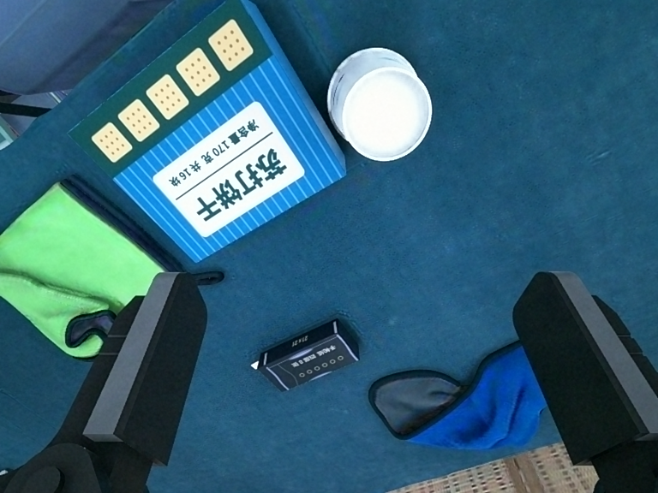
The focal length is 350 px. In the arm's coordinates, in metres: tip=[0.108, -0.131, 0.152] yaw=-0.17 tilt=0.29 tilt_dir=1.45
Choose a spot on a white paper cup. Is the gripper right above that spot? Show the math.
White paper cup: pixel (384, 108)
Where the gripper would land: (344, 135)
Offset right in the image ≈ 0.022 m
Offset up in the image ≈ 0.025 m
Image right, in the arm's axes = (cos(yaw), sin(yaw)) = (cos(-0.17), sin(-0.17)) = (0.986, -0.169)
Image up, in the arm's axes = (-sin(yaw), cos(yaw)) = (0.169, 0.986)
Move = offset right × image right + offset up × image up = 0.022 × (0.986, -0.169) + 0.025 × (0.169, 0.986) = (0.026, 0.021) m
Goal = tip + move = (0.108, -0.131) + (0.026, 0.021) = (0.134, -0.110) m
Distance to move = √(0.026² + 0.021²) = 0.033 m
Lined up (within 0.02 m)? 0.033 ≥ 0.02, so no
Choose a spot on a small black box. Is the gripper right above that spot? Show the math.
Small black box: pixel (309, 355)
Where the gripper would land: (344, 135)
Offset right in the image ≈ -0.035 m
Offset up in the image ≈ -0.256 m
Image right, in the arm's axes = (cos(yaw), sin(yaw)) = (cos(-0.17), sin(-0.17)) = (0.986, -0.169)
Image up, in the arm's axes = (-sin(yaw), cos(yaw)) = (0.169, 0.986)
Move = offset right × image right + offset up × image up = -0.035 × (0.986, -0.169) + (-0.256) × (0.169, 0.986) = (-0.078, -0.247) m
Goal = tip + move = (0.108, -0.131) + (-0.078, -0.247) = (0.030, -0.378) m
Distance to move = √((-0.078)² + (-0.247)²) = 0.259 m
Lined up (within 0.02 m)? 0.259 ≥ 0.02, so no
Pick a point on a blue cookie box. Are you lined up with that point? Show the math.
Blue cookie box: pixel (195, 112)
Where the gripper would land: (344, 135)
Offset right in the image ≈ -0.106 m
Offset up in the image ≈ 0.017 m
Image right, in the arm's axes = (cos(yaw), sin(yaw)) = (cos(-0.17), sin(-0.17)) = (0.986, -0.169)
Image up, in the arm's axes = (-sin(yaw), cos(yaw)) = (0.169, 0.986)
Move = offset right × image right + offset up × image up = -0.106 × (0.986, -0.169) + 0.017 × (0.169, 0.986) = (-0.102, 0.035) m
Goal = tip + move = (0.108, -0.131) + (-0.102, 0.035) = (0.006, -0.096) m
Distance to move = √((-0.102)² + 0.035²) = 0.108 m
Lined up (within 0.02 m)? 0.108 ≥ 0.02, so no
